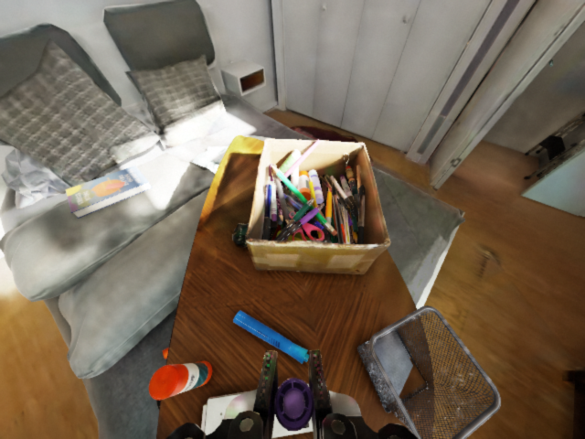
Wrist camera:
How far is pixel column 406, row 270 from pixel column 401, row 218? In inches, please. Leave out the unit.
10.5
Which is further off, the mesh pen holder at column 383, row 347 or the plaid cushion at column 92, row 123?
plaid cushion
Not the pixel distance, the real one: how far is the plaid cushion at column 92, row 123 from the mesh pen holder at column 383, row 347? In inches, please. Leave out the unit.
59.0
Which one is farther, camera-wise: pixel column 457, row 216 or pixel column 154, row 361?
pixel column 457, row 216
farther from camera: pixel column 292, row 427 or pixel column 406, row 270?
pixel column 406, row 270
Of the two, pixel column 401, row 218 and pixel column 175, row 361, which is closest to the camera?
pixel column 175, row 361
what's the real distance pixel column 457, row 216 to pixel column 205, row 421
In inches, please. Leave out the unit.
49.7
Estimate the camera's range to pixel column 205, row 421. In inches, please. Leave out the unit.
9.5
